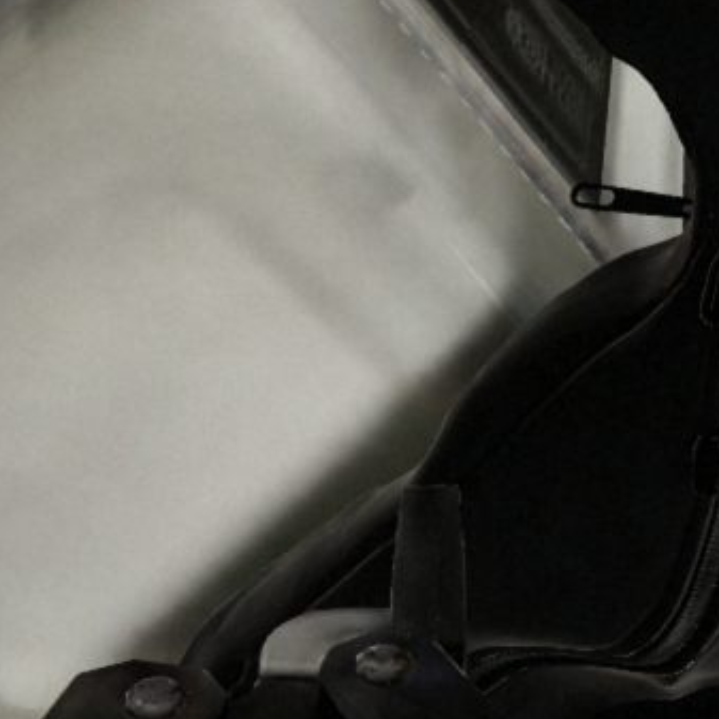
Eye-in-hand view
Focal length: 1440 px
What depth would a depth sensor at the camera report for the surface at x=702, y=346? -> 24.7 centimeters
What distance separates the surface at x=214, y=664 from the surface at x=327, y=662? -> 23.8 centimeters
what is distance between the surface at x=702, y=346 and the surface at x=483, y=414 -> 6.0 centimeters
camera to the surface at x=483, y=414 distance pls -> 29.5 centimeters
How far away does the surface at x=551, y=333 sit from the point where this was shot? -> 28.3 centimeters
